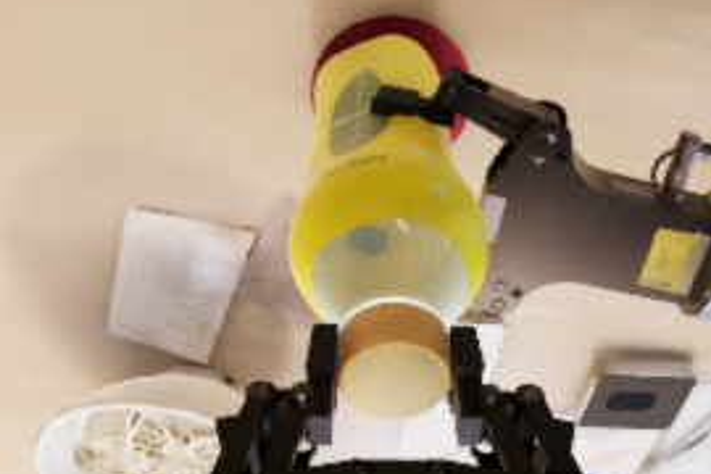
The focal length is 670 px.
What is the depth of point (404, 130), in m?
0.24
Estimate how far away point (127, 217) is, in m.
0.41
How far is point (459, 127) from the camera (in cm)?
38.5
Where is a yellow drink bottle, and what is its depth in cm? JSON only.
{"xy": [414, 217], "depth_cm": 20.0}
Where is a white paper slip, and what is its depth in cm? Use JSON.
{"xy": [151, 298], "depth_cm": 44.1}
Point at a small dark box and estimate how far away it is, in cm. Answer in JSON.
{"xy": [612, 388], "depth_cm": 45.5}
